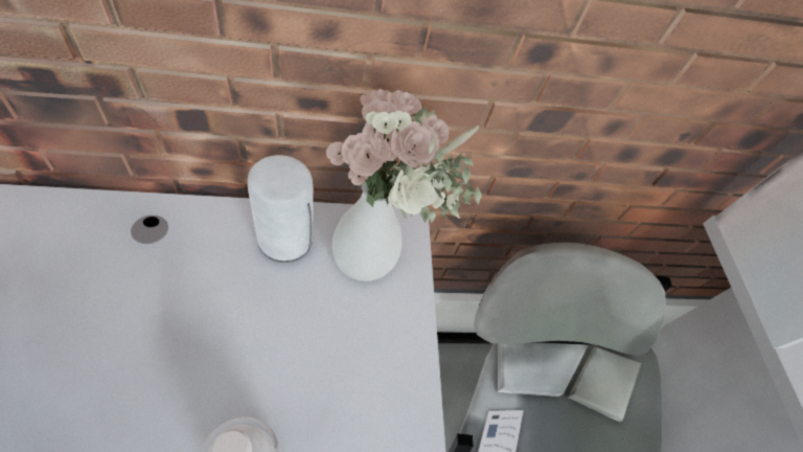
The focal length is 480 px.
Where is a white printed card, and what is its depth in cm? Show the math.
Position in the image: (491, 439)
Edges: (483, 427), (518, 434)
Apparent size = √((518 − 483)² + (434 − 427)²) = 36 px
Actual size ≈ 7.5 cm
Depth = focal length × actual size / apparent size = 480 × 7.5 / 36 = 100.0 cm
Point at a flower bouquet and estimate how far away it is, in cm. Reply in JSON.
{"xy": [376, 149], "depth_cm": 57.5}
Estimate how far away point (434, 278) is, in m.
1.229
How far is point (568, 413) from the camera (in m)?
1.049
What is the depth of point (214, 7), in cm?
57.4
